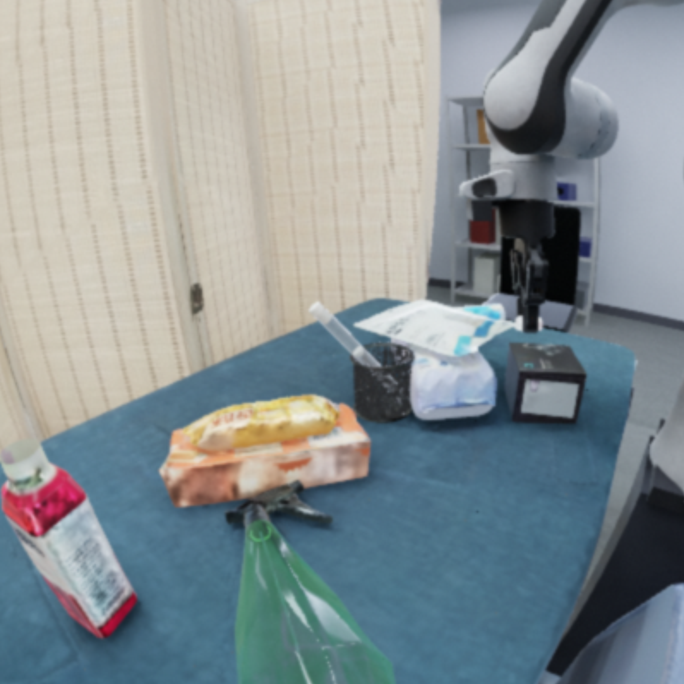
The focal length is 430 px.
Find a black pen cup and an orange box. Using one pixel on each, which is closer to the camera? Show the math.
Black pen cup: at (369, 405), depth ≈ 58.2 cm
Orange box: at (184, 460), depth ≈ 45.4 cm
Compare the depths: 45.4 < 58.2
Closer: orange box
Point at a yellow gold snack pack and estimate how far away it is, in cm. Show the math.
Position in the image: (270, 429)
Edges: (185, 434), (340, 411)
Size in pixels = √((340 - 185)² + (434 - 411)²) = 157 px
Physical size ≈ 17.8 cm
Distance = focal length · physical size / size in pixels = 430 · 17.8 / 157 = 48.8 cm
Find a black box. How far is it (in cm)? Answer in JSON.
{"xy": [540, 378], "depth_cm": 50.5}
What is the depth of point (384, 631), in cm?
29.5
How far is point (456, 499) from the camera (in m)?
0.427
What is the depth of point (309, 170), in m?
1.129
